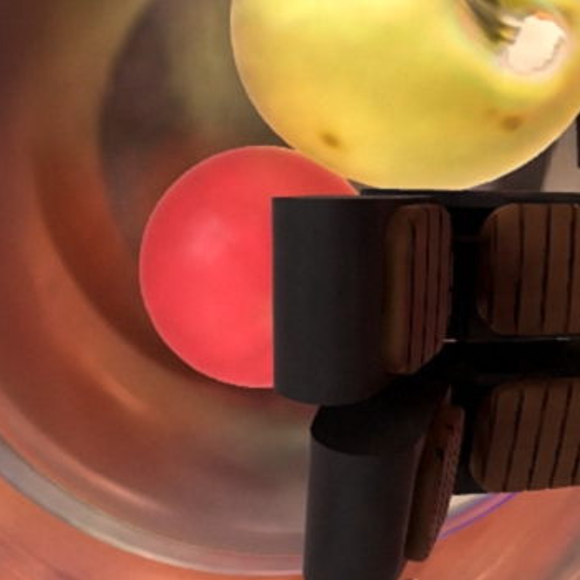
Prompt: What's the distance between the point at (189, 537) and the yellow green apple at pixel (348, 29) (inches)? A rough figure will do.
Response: 5

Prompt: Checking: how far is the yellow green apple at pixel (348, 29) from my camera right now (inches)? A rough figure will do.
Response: 3

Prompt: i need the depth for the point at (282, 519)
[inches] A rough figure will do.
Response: 5

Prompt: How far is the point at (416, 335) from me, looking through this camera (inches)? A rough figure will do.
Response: 2

